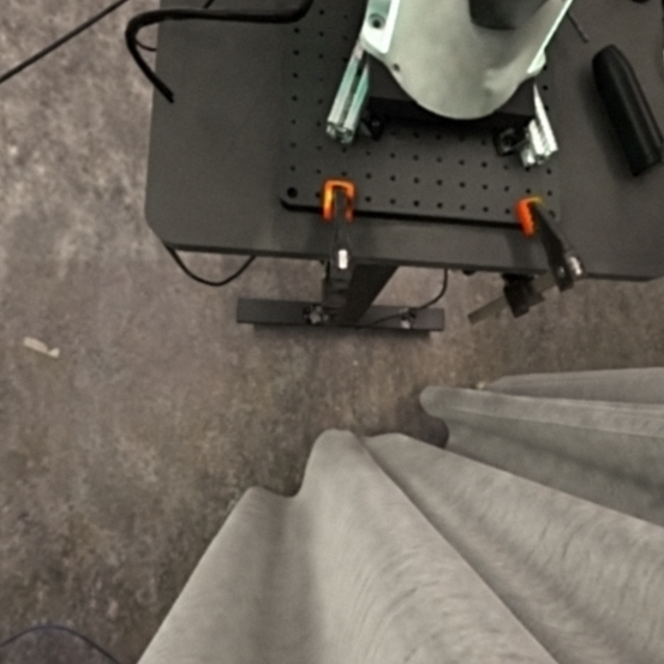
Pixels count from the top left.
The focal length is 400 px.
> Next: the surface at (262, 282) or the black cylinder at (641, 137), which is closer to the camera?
the black cylinder at (641, 137)
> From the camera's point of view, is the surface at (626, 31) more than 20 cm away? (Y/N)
Y
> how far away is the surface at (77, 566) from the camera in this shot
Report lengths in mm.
approximately 1120 mm
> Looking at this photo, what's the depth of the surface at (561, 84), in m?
approximately 0.478 m
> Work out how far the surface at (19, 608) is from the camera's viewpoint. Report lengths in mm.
approximately 1095 mm
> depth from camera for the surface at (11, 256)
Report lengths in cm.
approximately 127.4 cm
